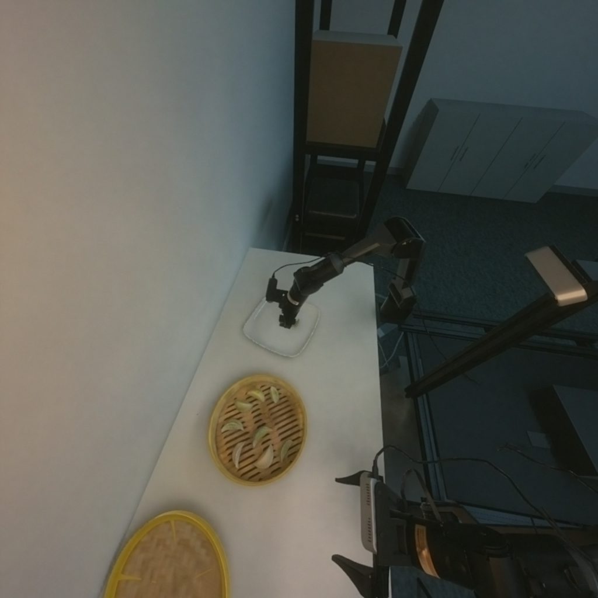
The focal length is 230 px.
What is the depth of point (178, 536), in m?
0.485
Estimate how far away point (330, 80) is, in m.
1.129
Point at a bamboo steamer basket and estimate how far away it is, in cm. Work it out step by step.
Pixel: (230, 467)
Edge pixels: (208, 430), (307, 430)
Size in the image = 307 - 208 = 99 px
Real size ~ 26.3 cm
Distance from the camera = focal length * real size / size in the image = 230 * 26.3 / 99 = 61.1 cm
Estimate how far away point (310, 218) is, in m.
1.752
